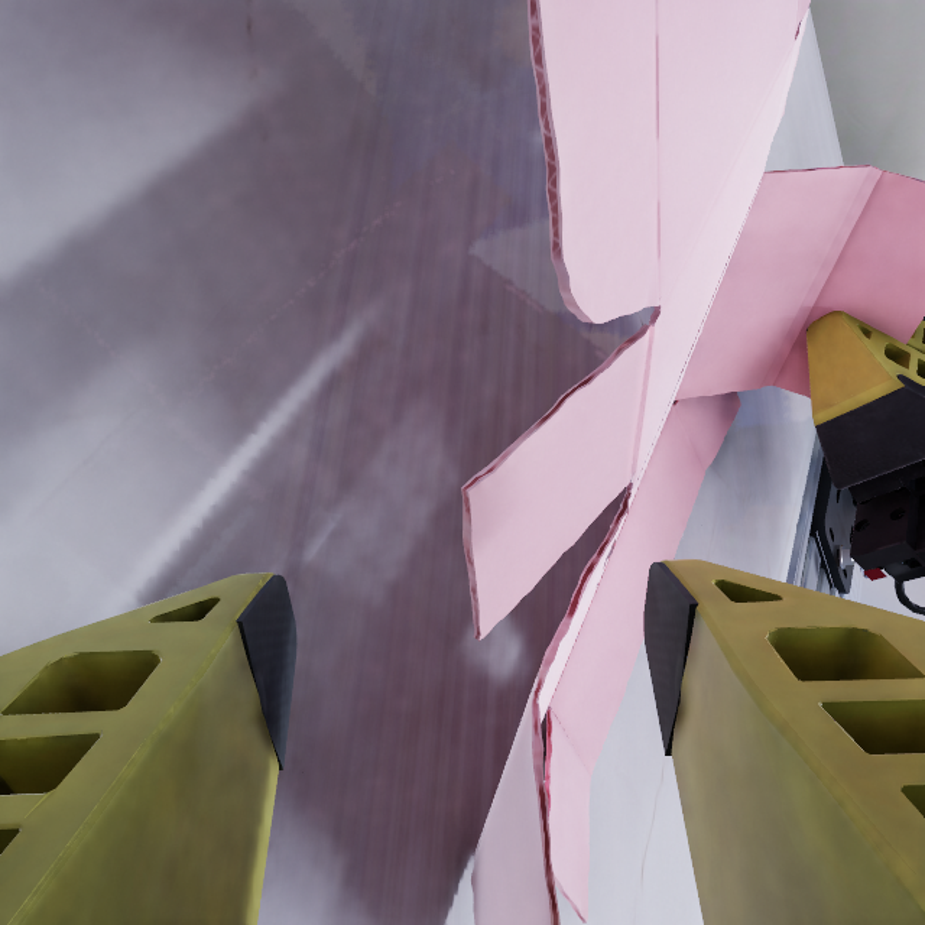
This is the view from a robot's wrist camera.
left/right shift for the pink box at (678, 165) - 3 cm to the right
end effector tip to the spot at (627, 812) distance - 20 cm
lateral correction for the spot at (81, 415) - 6 cm to the left
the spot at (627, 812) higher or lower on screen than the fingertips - lower
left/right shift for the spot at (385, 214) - 2 cm to the left
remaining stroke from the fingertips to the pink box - 5 cm
